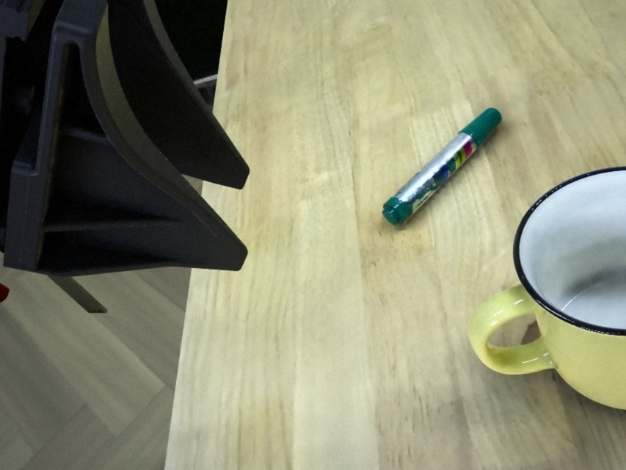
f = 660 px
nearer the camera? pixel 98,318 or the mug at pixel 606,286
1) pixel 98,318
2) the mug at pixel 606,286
2

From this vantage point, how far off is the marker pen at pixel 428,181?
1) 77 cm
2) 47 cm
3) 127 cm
2

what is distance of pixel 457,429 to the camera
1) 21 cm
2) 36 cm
2

